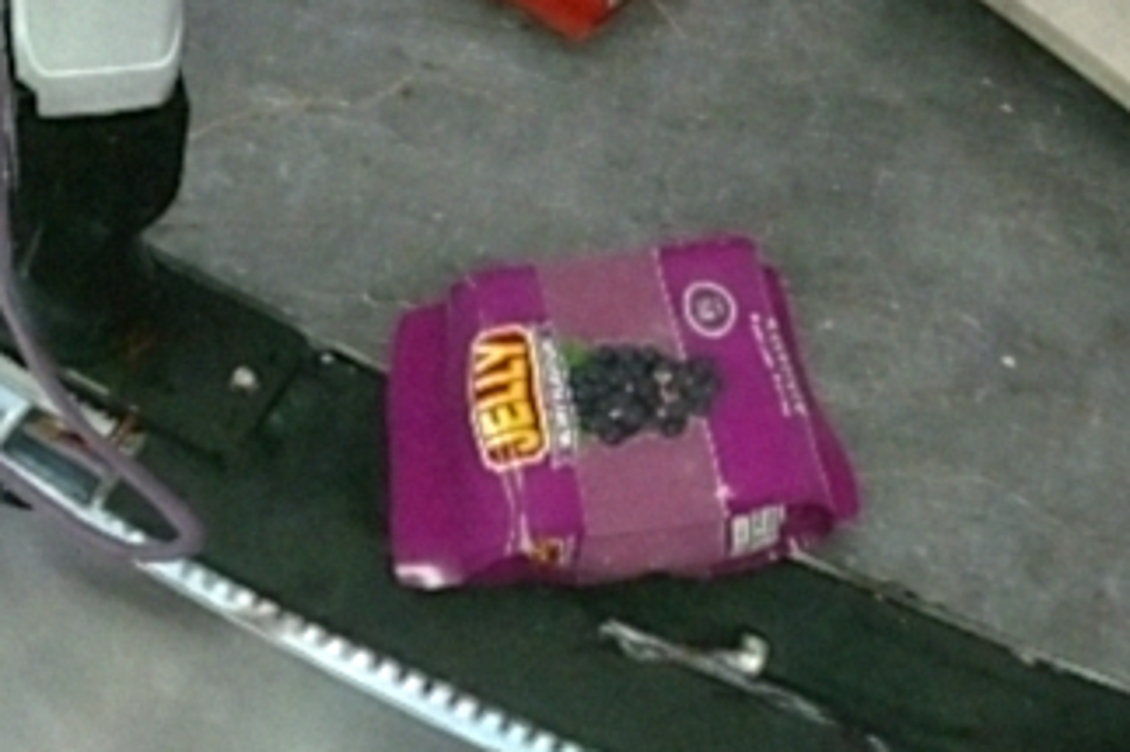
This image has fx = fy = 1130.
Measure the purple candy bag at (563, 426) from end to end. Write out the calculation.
Real size: about 18.5 cm
Edge pixels: (391, 449), (814, 393)
Apparent size = sqrt((814 - 391)^2 + (449 - 393)^2) = 427 px
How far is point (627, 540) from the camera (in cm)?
42.0
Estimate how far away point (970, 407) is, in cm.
53.7
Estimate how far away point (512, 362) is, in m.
0.45
